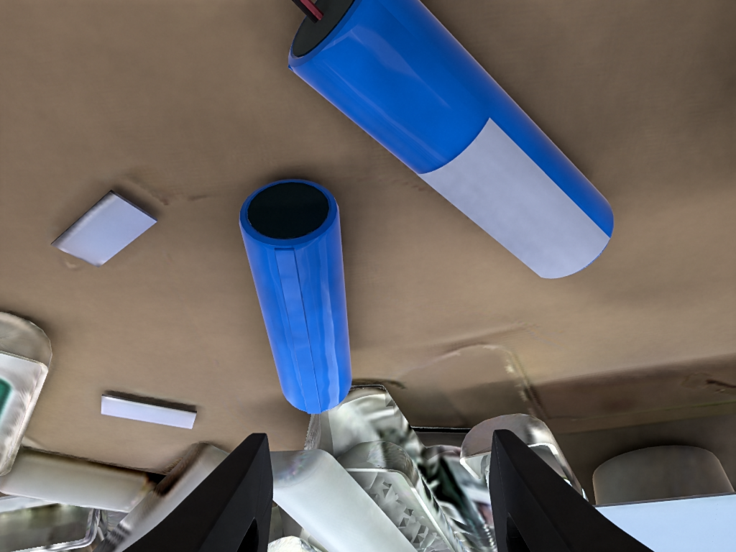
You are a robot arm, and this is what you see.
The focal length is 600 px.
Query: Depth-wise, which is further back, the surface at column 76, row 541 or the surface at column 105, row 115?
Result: My answer is the surface at column 76, row 541.
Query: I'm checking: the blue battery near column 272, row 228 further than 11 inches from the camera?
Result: No.
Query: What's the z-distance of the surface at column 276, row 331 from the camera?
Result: It's roughly 5.9 inches from the lens.
